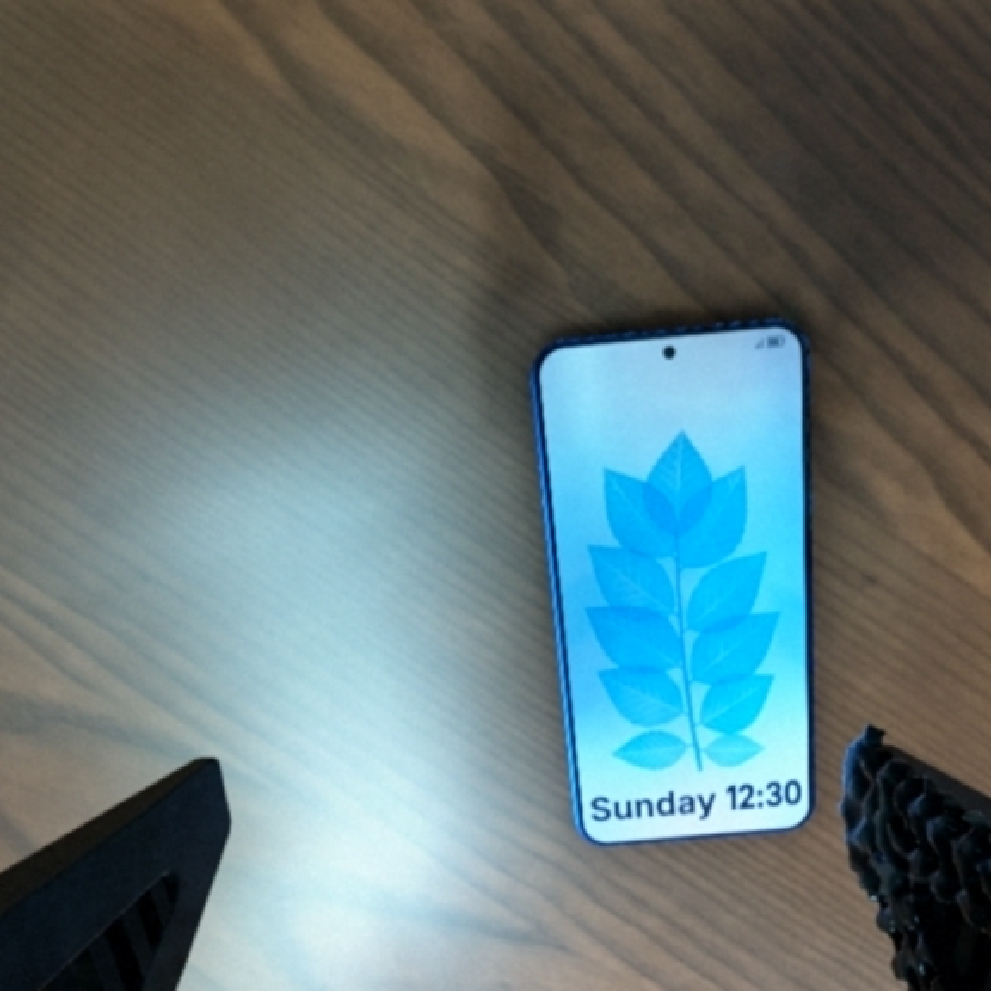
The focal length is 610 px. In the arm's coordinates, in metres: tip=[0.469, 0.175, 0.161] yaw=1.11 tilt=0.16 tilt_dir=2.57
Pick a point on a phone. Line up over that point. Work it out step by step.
Phone: pixel (713, 446)
Spot straight below the gripper: (538, 576)
Gap right in the image ≈ 0.049 m
Gap up in the image ≈ 0.041 m
Image right, in the arm's axes = (cos(yaw), sin(yaw)) = (cos(1.11), sin(1.11)) = (0.445, 0.896)
Image up, in the arm's axes = (-sin(yaw), cos(yaw)) = (-0.896, 0.445)
Move = gap right · image right + gap up · image up = 0.049 · (0.445, 0.896) + 0.041 · (-0.896, 0.445) = (-0.015, 0.062) m
Target = tip + move = (0.469, 0.175) + (-0.015, 0.062) = (0.454, 0.237) m
Length of the move = √((-0.015)² + 0.062²) = 0.064 m
Already lined up (within 0.02 m)? 0.064 ≥ 0.02, so no
